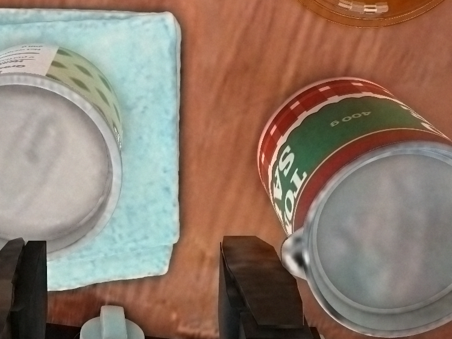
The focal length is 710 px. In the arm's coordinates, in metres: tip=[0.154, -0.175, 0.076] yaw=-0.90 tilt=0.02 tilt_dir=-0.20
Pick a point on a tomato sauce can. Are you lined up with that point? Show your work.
Tomato sauce can: at (320, 122)
Spot straight below the gripper: (132, 157)
Gap right in the picture ≈ 0.068 m
Gap up in the picture ≈ 0.026 m
Picture right, in the arm's axes = (cos(yaw), sin(yaw)) = (cos(-0.90), sin(-0.90)) = (0.622, -0.783)
Picture up, in the arm's axes = (-sin(yaw), cos(yaw)) = (0.783, 0.622)
Move = gap right × picture right + gap up × picture up = 0.068 × (0.622, -0.783) + 0.026 × (0.783, 0.622) = (0.063, -0.037) m
Target = tip + move = (0.154, -0.175) + (0.063, -0.037) = (0.217, -0.212) m
Distance to move = √(0.063² + (-0.037)²) = 0.073 m
Lined up (within 0.02 m)? 0.073 ≥ 0.02, so no
